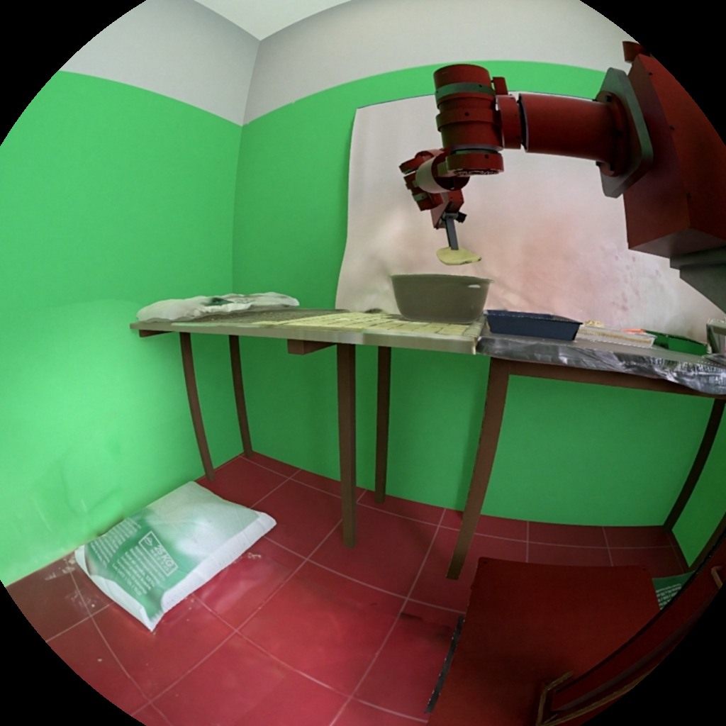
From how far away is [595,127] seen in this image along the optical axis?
0.558 feet

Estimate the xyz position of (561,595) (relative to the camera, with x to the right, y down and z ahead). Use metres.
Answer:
(0.493, 0.577, 0.434)

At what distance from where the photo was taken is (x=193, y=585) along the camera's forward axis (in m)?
0.63

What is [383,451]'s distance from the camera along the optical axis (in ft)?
3.78

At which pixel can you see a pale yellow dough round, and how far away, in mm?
(453,258), 697 mm

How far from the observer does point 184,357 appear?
114.4 centimetres

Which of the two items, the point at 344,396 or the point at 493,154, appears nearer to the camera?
the point at 493,154

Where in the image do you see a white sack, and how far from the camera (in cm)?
(196, 310), 80.4 cm

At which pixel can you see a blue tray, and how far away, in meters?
[522, 323], 0.609 meters

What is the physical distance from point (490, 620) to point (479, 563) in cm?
18.2

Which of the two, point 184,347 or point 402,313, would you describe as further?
point 184,347

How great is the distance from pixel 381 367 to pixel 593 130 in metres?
0.96

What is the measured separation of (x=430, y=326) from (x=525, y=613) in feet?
2.37

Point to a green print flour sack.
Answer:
[197, 535]

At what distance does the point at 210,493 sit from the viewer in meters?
1.00

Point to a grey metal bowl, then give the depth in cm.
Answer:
(453, 308), 65.0 cm

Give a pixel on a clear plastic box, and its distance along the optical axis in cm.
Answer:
[606, 330], 60.1 cm

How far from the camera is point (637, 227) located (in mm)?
229

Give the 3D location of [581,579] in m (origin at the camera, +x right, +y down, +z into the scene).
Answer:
(0.577, 0.571, 0.459)

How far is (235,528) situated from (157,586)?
1.249 ft

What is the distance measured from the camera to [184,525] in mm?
759

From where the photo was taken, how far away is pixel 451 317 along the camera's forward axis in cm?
66.4

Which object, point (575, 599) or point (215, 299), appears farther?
point (215, 299)
